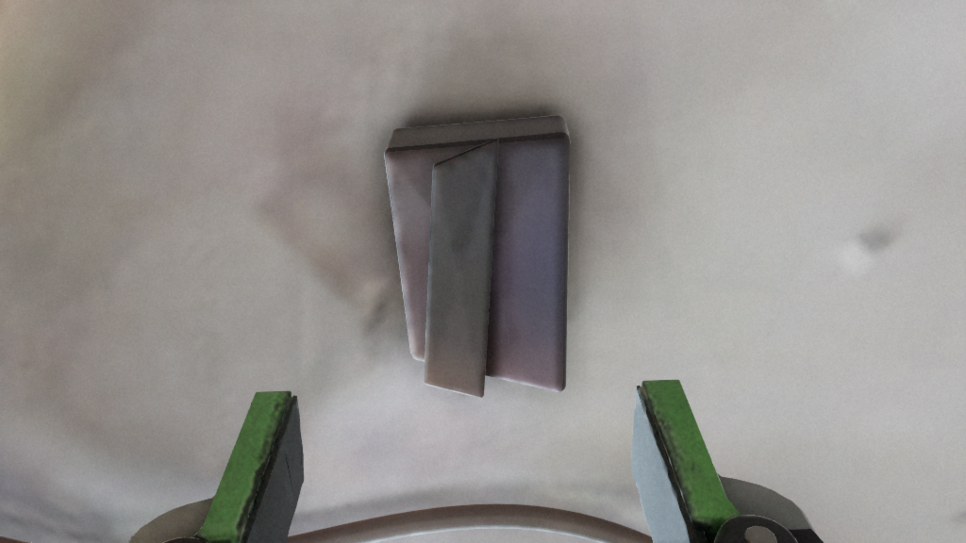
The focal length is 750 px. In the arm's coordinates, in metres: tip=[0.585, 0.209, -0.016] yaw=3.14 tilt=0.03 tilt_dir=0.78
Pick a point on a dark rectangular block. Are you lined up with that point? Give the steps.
Dark rectangular block: pixel (483, 254)
Spot straight below the gripper: (468, 295)
Error right in the picture ≈ 0.004 m
Error up in the picture ≈ 0.012 m
Picture right, in the arm's axes = (cos(yaw), sin(yaw)) = (cos(3.14), sin(3.14)) = (-1.000, 0.002)
Picture up, in the arm's axes = (-sin(yaw), cos(yaw)) = (-0.002, -1.000)
Move = error right × picture right + error up × picture up = 0.004 × (-1.000, 0.002) + 0.012 × (-0.002, -1.000) = (-0.004, -0.012) m
Goal = tip + move = (0.585, 0.209) + (-0.004, -0.012) = (0.581, 0.197) m
Length of the move = √((-0.004)² + (-0.012)²) = 0.013 m
Lined up (within 0.02 m)? 0.013 < 0.02, so yes
